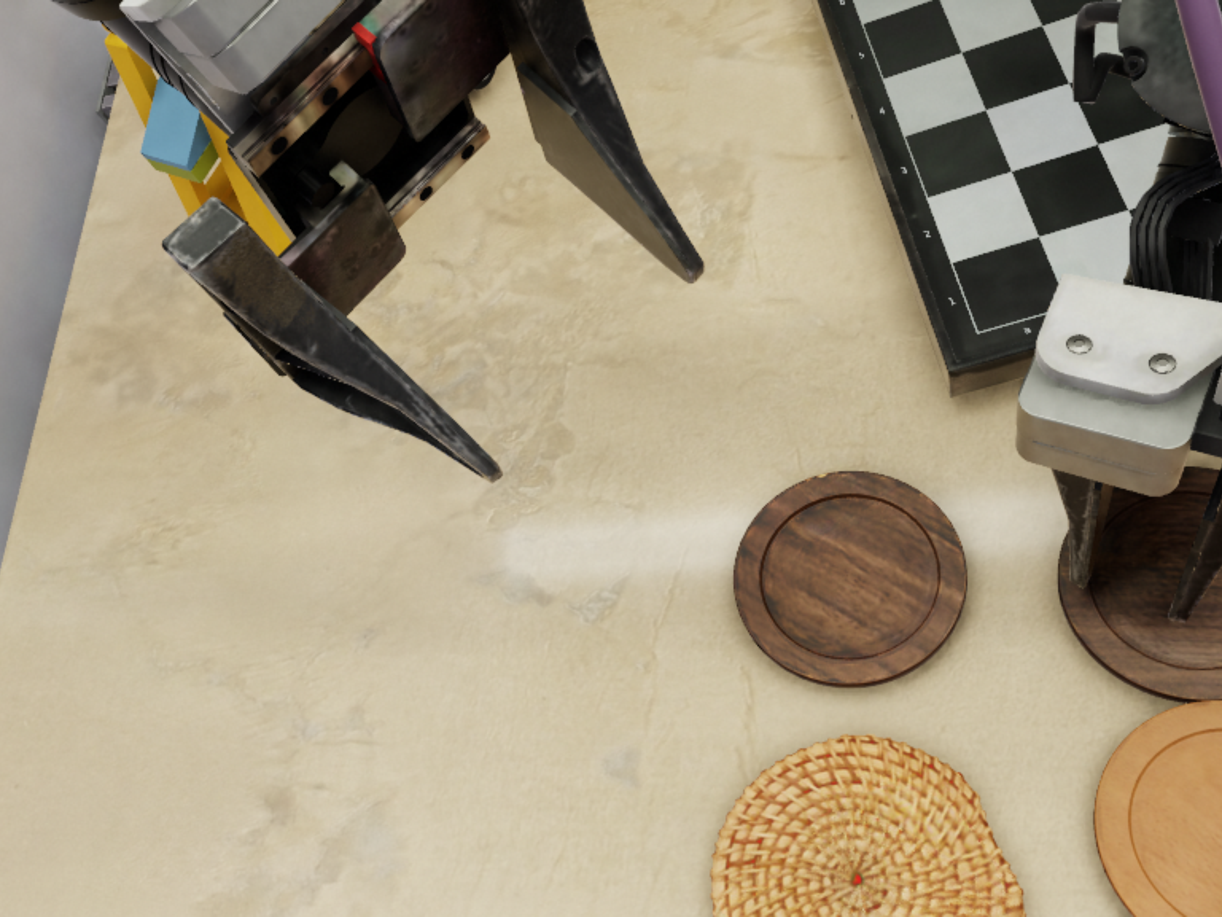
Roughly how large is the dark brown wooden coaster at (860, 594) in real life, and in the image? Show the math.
True size ~ 9.0 cm
Edges: (733, 579), (967, 579)
Size in pixels = 967 - 733 = 234 px
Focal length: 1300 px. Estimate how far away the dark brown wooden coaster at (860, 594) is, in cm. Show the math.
Distance from the camera = focal length * true size / size in pixels = 1300 * 9.0 / 234 = 50.0 cm
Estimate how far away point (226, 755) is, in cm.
58.1
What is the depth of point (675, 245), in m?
0.41
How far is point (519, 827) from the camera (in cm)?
52.4
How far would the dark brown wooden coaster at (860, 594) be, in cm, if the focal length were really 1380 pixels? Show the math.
Distance from the camera = focal length * true size / size in pixels = 1380 * 9.0 / 234 = 53.1 cm
